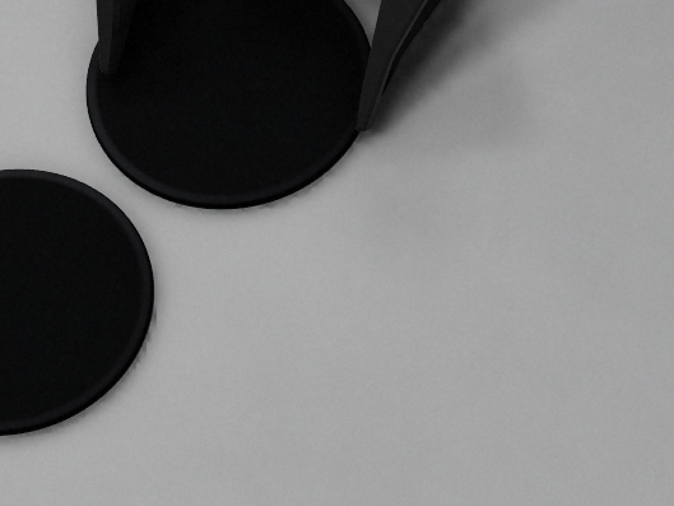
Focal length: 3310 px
Question: How far is the spot at pixel column 437, row 435 from me, looking through this camera?
[1] 0.57 m [2] 0.13 m [3] 1.21 m [4] 0.27 m
Answer: [3] 1.21 m

Question: How far is the spot at pixel column 547, row 469 from me, looking through this camera?
[1] 1.20 m [2] 0.27 m [3] 0.57 m
Answer: [1] 1.20 m

Question: How far is the spot at pixel column 645, row 198 from me, looking through this camera?
[1] 0.19 m [2] 0.67 m [3] 0.36 m [4] 1.25 m
Answer: [4] 1.25 m

Question: How far is the black coaster at pixel column 215, row 43 from me, looking through this camera?
[1] 1.30 m [2] 2.54 m
Answer: [1] 1.30 m

Question: How far is the spot at pixel column 515, row 314 from me, looking through this camera?
[1] 1.23 m [2] 0.81 m [3] 0.53 m
Answer: [1] 1.23 m

Question: How far is the spot at pixel column 520, row 323 from me, looking through this camera?
[1] 1.94 m [2] 1.23 m
Answer: [2] 1.23 m

Question: From this vantage point, how far off is the spot at pixel column 595, row 314?
[1] 1.23 m [2] 2.57 m
Answer: [1] 1.23 m

Question: The spot at pixel column 351, row 42 is how far from the camera?
[1] 1.29 m [2] 0.24 m [3] 0.42 m [4] 0.73 m
Answer: [1] 1.29 m

